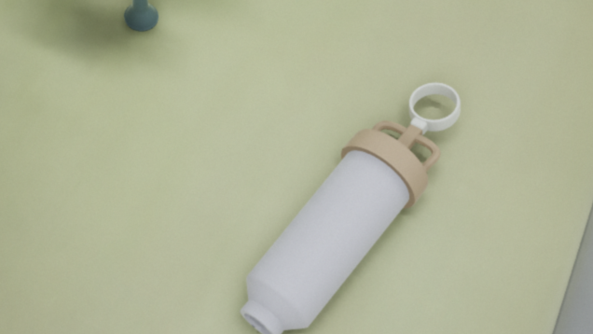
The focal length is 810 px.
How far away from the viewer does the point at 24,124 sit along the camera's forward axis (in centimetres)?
50.8

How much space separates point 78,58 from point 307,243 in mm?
204

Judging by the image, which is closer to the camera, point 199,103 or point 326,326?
point 326,326

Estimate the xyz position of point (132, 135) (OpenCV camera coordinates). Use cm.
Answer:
(-10.4, -2.0, 51.5)

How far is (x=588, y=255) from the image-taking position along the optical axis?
0.511m

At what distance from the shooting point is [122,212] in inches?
19.40

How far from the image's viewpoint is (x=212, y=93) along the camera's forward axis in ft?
1.754

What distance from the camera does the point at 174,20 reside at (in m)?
0.554

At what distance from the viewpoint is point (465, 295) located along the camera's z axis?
50.0cm

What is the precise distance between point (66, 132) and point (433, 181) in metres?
0.236

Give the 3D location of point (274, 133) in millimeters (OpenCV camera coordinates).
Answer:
(-14, -22, 528)

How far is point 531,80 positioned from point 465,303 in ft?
0.568

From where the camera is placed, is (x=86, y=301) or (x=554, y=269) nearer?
(x=86, y=301)

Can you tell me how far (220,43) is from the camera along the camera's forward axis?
551 mm

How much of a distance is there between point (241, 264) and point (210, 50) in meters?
0.151

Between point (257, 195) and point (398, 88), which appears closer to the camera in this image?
point (257, 195)

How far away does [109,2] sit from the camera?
0.553m

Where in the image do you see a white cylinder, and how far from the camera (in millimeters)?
[284,282], 441 millimeters
